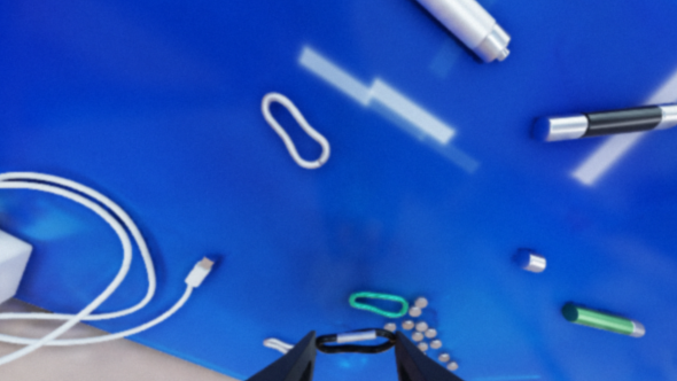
> Quick one: in the hand's frame, is the snap hook near (x=304, y=164) up or down from the tool line, and how far? Tell me briefly.
99 mm up in the wrist view.
> Is the green clip near (x=406, y=305) still farther away than 50 mm along the line the tool tip is pointing? True or false?
false
> Check whether the end effector's approach axis comes within 20 mm of the green clip near (x=406, y=305). True or false?
false
> how much further forward from fingertips to the snap hook near (x=304, y=164)
Tell me briefly.
About 12 mm.
